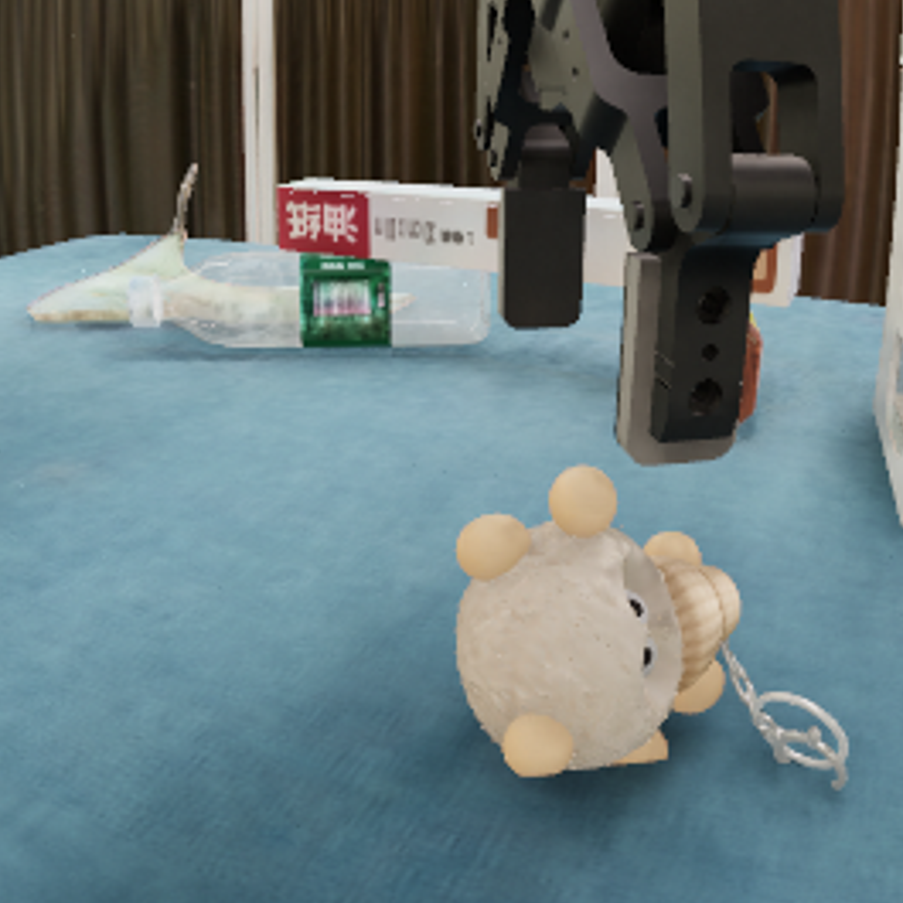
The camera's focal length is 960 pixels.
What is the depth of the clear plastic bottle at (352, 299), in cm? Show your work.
Actual size ~ 21.0 cm
Edge pixels: (153, 299), (490, 299)
Size in the image = 490 - 153 = 337 px
Depth = focal length * actual size / size in the image = 960 * 21.0 / 337 = 59.8 cm
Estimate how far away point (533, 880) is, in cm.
19.3
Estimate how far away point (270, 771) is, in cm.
23.3
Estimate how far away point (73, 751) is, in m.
0.237
